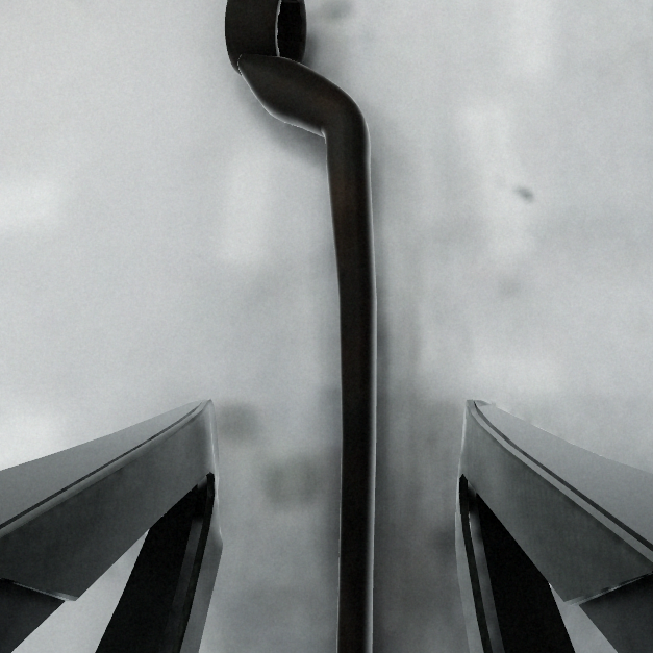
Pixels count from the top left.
### Measured only along the gripper's pointing direction, how far away from the fingertips is the black ring wrench at (266, 58)?
roughly 0.043 m

### Tell me whether the black ring wrench at (266, 58) is left or right of the end effector.
left

### Is my hand nearer to the spot at (405, 453) or to the spot at (501, 57)?
the spot at (405, 453)

### Figure out whether the spot at (466, 392) lies left or right of the hand.
right

### how far forward must the claw go to be level with the spot at (466, 392)
roughly 0.027 m

